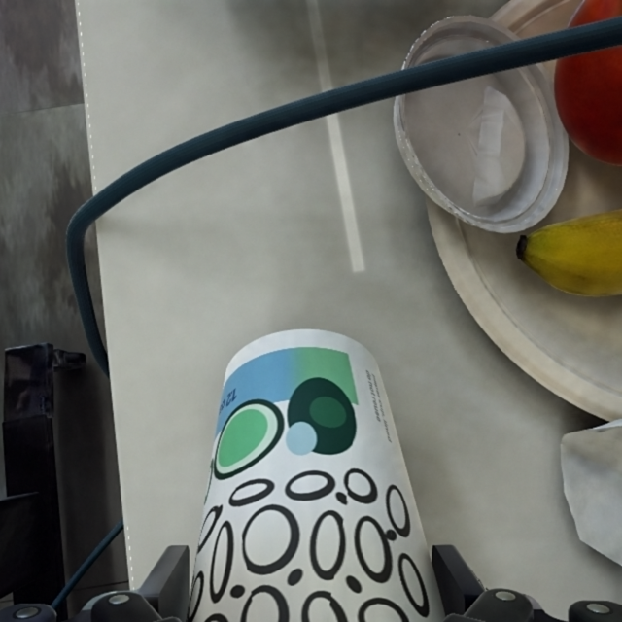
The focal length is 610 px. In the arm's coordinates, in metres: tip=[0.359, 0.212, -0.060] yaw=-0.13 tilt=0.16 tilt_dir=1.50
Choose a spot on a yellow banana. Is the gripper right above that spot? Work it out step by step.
Yellow banana: pixel (571, 263)
Where the gripper would land: (313, 547)
Error right in the picture ≈ 0.108 m
Error up in the picture ≈ 0.109 m
Picture right, in the arm's axes = (cos(yaw), sin(yaw)) = (cos(-0.13), sin(-0.13)) = (0.992, -0.130)
Picture up, in the arm's axes = (-sin(yaw), cos(yaw)) = (0.130, 0.992)
Move = error right * picture right + error up * picture up = 0.108 * (0.992, -0.130) + 0.109 * (0.130, 0.992) = (0.121, 0.094) m
Target = tip + move = (0.359, 0.212) + (0.121, 0.094) = (0.480, 0.306) m
Distance to move = sqrt(0.121^2 + 0.094^2) = 0.153 m
Lined up (within 0.02 m)? 0.153 >= 0.02, so no
